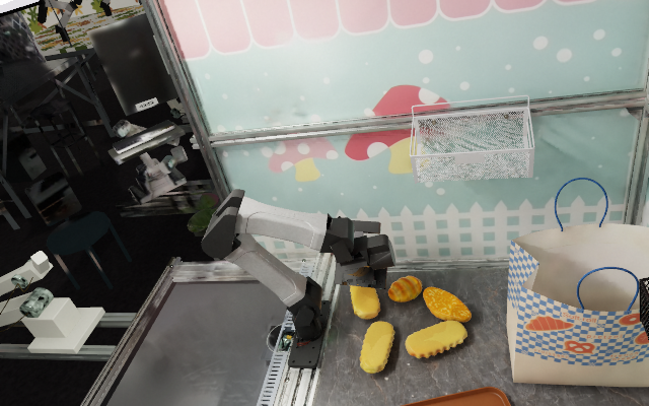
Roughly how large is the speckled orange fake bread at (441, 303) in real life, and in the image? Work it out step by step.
Real size ≈ 12.9 cm
Edge pixels: (422, 294), (470, 318)
Size in pixels = √((470 - 422)² + (318 - 294)²) = 54 px
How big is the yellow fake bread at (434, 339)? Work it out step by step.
Real size ≈ 14.0 cm
Edge pixels: (407, 351), (464, 327)
Size in pixels = √((464 - 407)² + (351 - 327)²) = 62 px
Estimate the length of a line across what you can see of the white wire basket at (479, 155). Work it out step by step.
Real size ≈ 25.9 cm
Edge pixels: (410, 142), (533, 136)
Size in pixels = √((533 - 410)² + (142 - 136)²) = 123 px
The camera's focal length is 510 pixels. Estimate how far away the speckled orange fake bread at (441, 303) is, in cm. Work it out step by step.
Depth = focal length × real size / size in pixels = 510 × 12.9 / 54 = 121.8 cm
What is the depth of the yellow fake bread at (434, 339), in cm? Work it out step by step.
Depth = focal length × real size / size in pixels = 510 × 14.0 / 62 = 115.2 cm
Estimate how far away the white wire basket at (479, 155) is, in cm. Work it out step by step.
Depth = focal length × real size / size in pixels = 510 × 25.9 / 123 = 107.4 cm
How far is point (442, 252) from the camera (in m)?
1.42
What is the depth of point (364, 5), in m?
1.07
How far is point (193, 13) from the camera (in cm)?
115.8
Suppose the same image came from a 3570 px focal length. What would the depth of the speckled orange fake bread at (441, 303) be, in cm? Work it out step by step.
Depth = focal length × real size / size in pixels = 3570 × 12.9 / 54 = 852.8 cm
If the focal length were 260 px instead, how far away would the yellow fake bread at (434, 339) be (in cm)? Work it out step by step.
Depth = focal length × real size / size in pixels = 260 × 14.0 / 62 = 58.7 cm
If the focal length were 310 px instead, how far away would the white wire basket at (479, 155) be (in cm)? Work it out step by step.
Depth = focal length × real size / size in pixels = 310 × 25.9 / 123 = 65.3 cm
